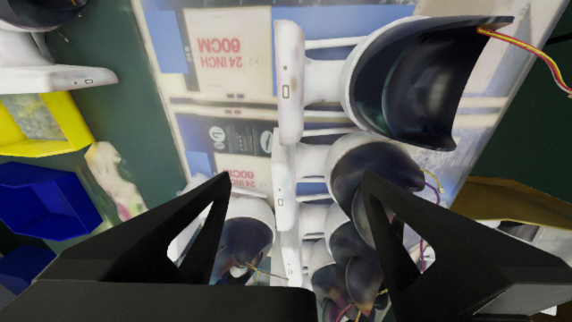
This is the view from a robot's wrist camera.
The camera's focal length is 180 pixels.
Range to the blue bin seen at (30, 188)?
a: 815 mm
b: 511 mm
b
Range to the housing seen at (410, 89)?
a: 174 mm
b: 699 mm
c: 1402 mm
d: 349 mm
a
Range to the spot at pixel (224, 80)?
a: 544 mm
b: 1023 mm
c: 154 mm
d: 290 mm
d
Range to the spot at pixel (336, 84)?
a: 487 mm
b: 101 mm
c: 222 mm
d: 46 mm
c
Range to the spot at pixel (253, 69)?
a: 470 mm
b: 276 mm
b
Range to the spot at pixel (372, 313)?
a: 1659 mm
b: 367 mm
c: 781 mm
b
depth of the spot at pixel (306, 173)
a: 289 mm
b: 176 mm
a
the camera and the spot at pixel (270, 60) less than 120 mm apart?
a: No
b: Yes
a
